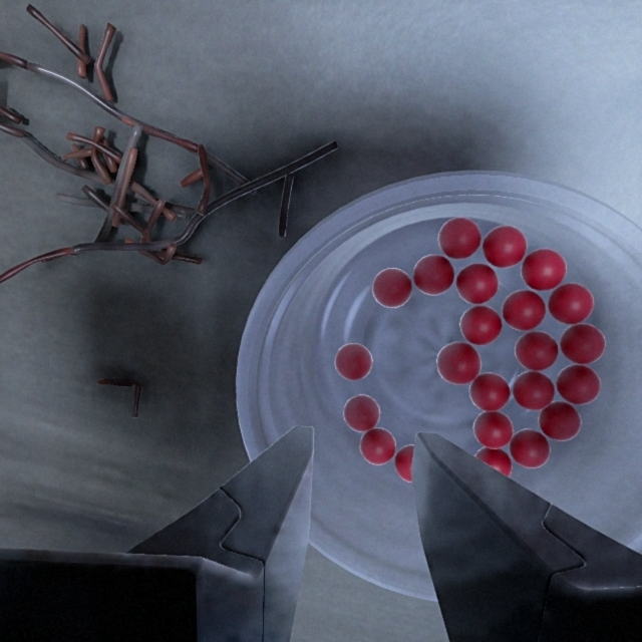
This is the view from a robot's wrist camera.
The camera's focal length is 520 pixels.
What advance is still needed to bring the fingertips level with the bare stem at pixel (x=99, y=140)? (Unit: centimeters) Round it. Looks like 8 cm.
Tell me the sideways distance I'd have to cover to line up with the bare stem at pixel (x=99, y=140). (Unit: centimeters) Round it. Should be 8 cm to the left.
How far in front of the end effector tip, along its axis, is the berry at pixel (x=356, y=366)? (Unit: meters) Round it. 0.06 m more.
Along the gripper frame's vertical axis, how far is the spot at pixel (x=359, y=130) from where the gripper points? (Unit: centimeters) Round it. In gripper coordinates, the vertical correction needed to align with the spot at pixel (x=359, y=130) is 7 cm up.
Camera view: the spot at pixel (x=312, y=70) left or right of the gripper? Easy: left.
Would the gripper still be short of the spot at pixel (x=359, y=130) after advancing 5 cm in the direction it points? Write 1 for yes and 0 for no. 1
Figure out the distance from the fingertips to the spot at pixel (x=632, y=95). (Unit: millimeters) 132 mm away.
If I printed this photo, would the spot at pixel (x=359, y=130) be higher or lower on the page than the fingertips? The spot at pixel (x=359, y=130) is higher in the photo.
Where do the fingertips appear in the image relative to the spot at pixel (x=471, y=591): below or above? In the image, the fingertips are above the spot at pixel (x=471, y=591).
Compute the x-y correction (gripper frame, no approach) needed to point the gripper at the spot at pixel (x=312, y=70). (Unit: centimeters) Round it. The gripper should go 1 cm to the left and 9 cm up.
